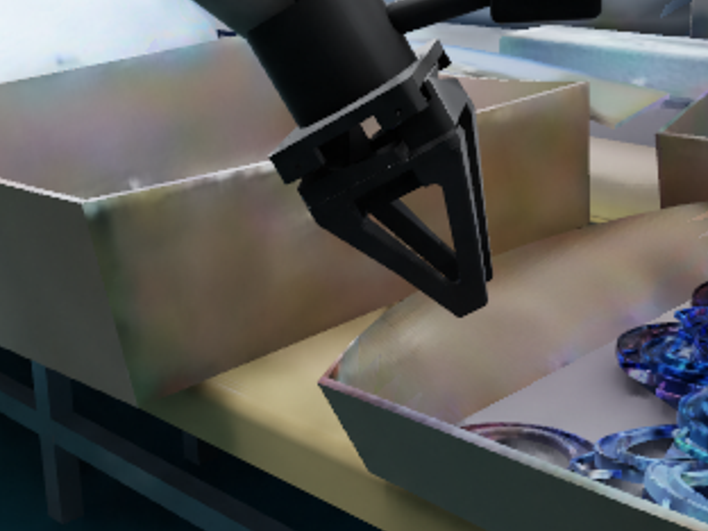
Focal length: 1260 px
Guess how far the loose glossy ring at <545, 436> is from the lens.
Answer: 54.6 centimeters
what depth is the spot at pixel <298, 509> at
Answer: 197.7 centimeters
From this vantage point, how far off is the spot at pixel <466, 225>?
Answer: 51.0 centimeters
